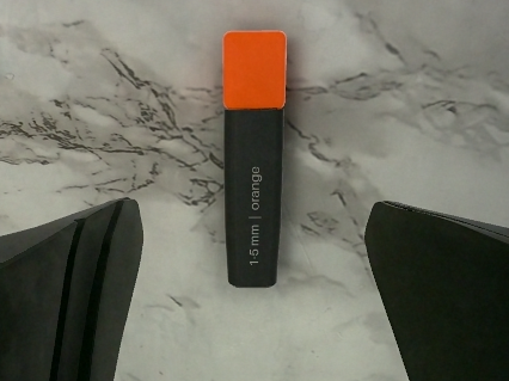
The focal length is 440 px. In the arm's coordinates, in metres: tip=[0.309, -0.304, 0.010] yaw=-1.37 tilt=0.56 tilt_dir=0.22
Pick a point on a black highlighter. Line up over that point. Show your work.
Black highlighter: pixel (262, 191)
Spot straight below the gripper: (246, 140)
Gap right in the image ≈ 0.007 m
Gap up in the image ≈ -0.020 m
Image right, in the arm's axes = (cos(yaw), sin(yaw)) = (cos(-1.37), sin(-1.37)) = (0.199, -0.980)
Image up, in the arm's axes = (-sin(yaw), cos(yaw)) = (0.980, 0.199)
Move = gap right * image right + gap up * image up = 0.007 * (0.199, -0.980) + (-0.020) * (0.980, 0.199) = (-0.018, -0.011) m
Goal = tip + move = (0.309, -0.304) + (-0.018, -0.011) = (0.291, -0.315) m
Length of the move = sqrt((-0.018)^2 + (-0.011)^2) = 0.021 m
Already lined up (within 0.02 m)? 0.021 >= 0.02, so no
